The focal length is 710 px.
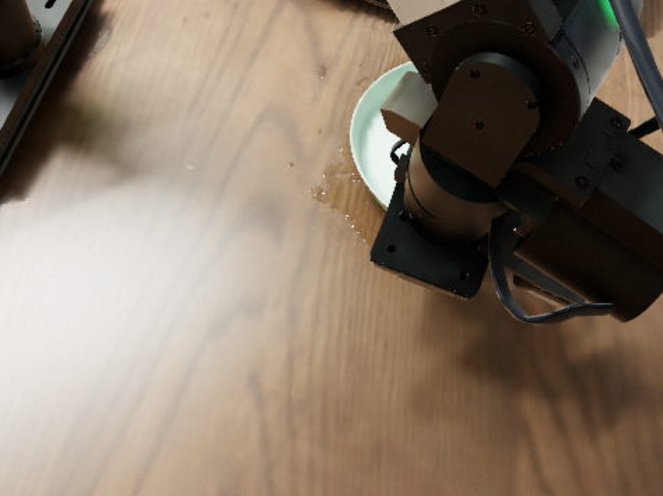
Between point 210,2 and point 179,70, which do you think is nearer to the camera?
point 179,70

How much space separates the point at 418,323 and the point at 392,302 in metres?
0.024

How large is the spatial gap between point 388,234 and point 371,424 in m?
0.128

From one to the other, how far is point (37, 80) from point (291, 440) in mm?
335

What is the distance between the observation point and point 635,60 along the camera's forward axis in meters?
0.193

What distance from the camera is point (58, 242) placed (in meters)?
0.502

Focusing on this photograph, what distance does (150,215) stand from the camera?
20.42 inches

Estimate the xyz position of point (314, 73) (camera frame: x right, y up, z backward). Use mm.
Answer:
(-14, 146, -601)

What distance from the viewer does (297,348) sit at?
1.557 ft

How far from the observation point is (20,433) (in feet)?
1.425

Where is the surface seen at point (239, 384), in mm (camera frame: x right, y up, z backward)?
(-59, -88, -459)

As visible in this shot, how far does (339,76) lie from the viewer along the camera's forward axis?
1.973 feet

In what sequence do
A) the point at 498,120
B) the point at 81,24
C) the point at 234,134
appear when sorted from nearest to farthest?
the point at 498,120 < the point at 234,134 < the point at 81,24

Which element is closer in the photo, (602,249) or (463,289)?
(602,249)

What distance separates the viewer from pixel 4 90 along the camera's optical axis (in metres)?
0.521

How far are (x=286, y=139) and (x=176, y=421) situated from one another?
0.235 metres

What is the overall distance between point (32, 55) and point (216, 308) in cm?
23.3

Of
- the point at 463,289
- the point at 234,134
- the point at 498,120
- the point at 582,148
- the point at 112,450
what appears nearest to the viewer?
the point at 498,120

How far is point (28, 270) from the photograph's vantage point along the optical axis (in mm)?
490

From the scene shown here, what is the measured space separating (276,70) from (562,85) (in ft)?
1.304

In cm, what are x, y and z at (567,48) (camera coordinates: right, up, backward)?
(7.6, 6.4, -22.8)

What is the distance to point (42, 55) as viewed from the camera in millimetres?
543

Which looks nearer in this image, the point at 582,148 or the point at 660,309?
the point at 582,148
